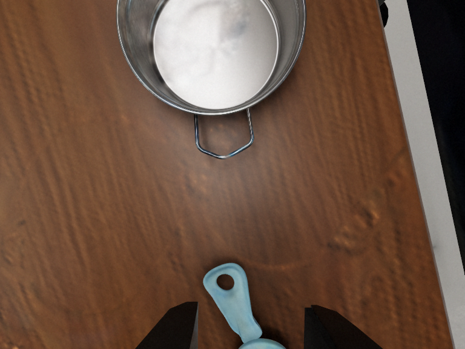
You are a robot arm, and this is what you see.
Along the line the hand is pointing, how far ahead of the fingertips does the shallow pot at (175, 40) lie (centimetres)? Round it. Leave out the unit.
7
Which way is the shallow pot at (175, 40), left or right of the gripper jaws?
left
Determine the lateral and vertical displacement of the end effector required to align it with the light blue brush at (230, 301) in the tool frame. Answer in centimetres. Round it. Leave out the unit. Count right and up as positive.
[-1, -4]
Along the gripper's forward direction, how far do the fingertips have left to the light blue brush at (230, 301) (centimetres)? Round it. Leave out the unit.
7
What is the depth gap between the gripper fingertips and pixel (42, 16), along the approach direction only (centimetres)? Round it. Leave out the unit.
7
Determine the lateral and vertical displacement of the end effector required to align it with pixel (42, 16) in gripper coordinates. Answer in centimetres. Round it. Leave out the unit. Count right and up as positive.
[-13, 16]
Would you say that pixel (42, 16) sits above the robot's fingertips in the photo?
yes
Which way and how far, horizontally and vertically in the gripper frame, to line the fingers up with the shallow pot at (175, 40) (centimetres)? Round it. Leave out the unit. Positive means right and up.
[-5, 14]
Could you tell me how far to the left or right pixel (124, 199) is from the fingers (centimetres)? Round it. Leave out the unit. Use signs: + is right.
-8
